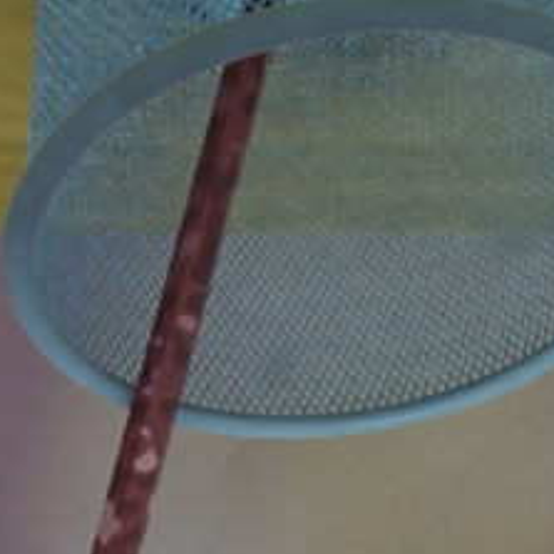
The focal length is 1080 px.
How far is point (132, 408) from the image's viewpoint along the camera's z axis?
159 mm

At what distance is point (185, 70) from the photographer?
0.366 feet

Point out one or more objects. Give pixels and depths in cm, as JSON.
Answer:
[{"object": "red pencil", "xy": [140, 438], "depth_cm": 15.7}]

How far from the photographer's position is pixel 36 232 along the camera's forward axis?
0.428ft

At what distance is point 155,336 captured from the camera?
0.161 m
